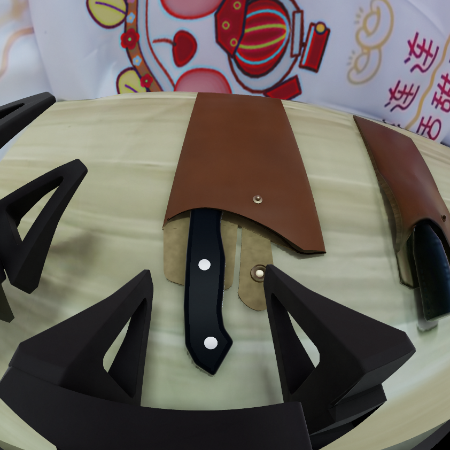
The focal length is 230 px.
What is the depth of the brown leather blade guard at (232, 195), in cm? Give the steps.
True span ≈ 12.1 cm
Opposite edges: (173, 181), (318, 217)
Span in pixels = √((318 - 173)² + (217 - 181)²) = 149 px
Distance = focal length · true span / span in pixels = 230 · 12.1 / 149 = 18.7 cm
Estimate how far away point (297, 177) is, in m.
0.188
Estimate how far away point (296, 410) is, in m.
0.029
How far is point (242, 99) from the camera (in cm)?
27.8
